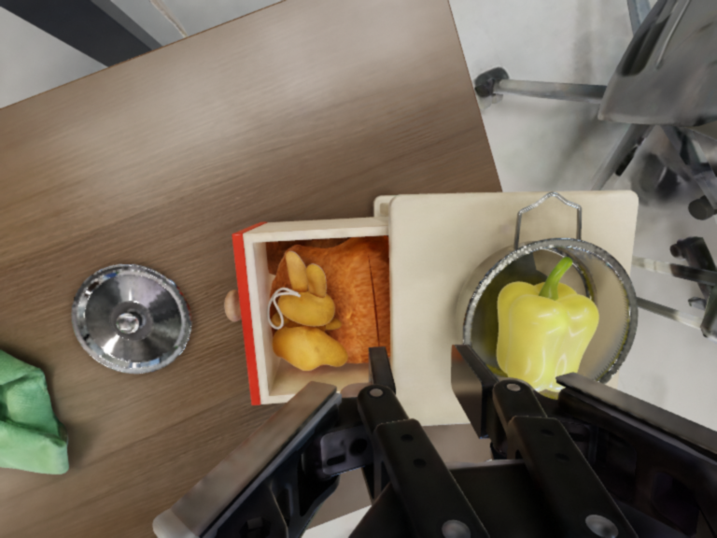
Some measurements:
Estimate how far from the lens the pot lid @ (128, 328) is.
31.9 cm
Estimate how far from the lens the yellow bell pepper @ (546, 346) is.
19.7 cm
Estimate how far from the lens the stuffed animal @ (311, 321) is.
24.8 cm
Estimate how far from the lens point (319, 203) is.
32.5 cm
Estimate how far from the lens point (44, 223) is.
31.1 cm
